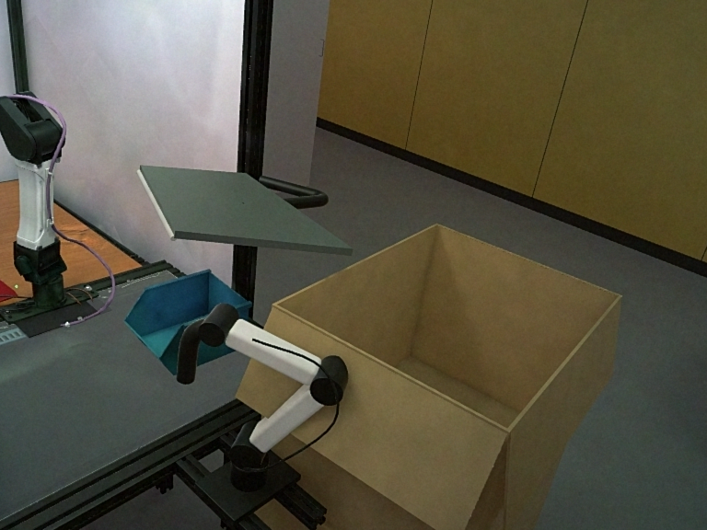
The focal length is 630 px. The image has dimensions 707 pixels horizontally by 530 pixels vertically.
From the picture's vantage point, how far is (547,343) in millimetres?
1292

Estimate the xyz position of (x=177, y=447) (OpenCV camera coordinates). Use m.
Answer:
(-0.299, 0.310, 1.073)

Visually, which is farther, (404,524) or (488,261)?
(488,261)

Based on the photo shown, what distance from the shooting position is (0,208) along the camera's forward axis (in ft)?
5.89

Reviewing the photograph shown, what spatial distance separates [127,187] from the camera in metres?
1.68

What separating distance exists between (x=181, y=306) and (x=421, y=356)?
56.0 centimetres

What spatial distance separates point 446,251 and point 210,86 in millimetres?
614

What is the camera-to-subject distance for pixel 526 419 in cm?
83.1

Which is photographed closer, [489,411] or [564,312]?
[564,312]

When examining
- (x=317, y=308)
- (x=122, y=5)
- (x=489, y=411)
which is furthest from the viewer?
(x=122, y=5)

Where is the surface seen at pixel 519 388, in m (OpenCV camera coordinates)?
(0.357, 0.266, 1.362)

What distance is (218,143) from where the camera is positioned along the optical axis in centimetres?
136.7

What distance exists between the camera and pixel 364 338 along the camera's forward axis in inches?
50.30

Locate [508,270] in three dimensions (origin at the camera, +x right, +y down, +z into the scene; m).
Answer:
(0.317, 0.010, 1.295)

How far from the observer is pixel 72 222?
178.1 cm

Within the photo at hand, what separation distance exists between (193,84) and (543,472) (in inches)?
40.69

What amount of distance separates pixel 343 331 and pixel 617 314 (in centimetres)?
50.6

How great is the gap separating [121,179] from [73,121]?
263 millimetres

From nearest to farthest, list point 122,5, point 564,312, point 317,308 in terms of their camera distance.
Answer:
point 317,308 < point 564,312 < point 122,5

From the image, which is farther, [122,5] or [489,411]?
[122,5]

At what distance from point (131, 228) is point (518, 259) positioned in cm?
104.3

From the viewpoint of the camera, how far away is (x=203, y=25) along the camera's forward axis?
1.30 meters

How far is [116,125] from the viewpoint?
64.28 inches
